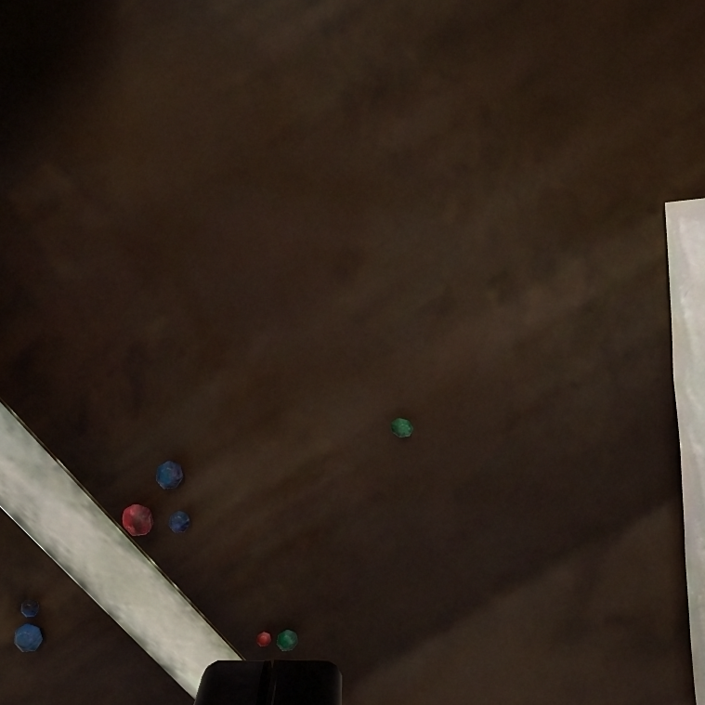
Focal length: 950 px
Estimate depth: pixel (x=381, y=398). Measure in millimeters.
Looks like 196 mm.
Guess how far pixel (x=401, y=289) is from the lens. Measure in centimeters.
Looks like 19.0 cm.
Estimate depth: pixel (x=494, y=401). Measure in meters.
Approximately 0.196 m.
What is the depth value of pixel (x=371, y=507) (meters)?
That's 0.202 m.
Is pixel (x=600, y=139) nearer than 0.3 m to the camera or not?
yes
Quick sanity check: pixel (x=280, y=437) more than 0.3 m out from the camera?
no
